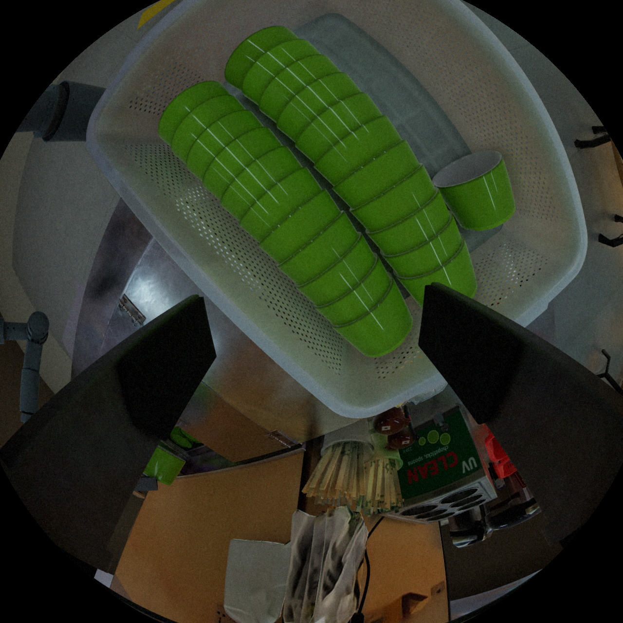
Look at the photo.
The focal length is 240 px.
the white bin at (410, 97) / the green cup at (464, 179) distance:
14.6 centimeters
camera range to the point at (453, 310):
6.9 centimeters
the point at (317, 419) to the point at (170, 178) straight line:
43.9 centimeters
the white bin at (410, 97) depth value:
22.3 centimeters
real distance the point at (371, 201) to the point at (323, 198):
5.2 centimeters
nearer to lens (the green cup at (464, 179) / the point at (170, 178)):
The point at (170, 178)
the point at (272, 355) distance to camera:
25.3 centimeters
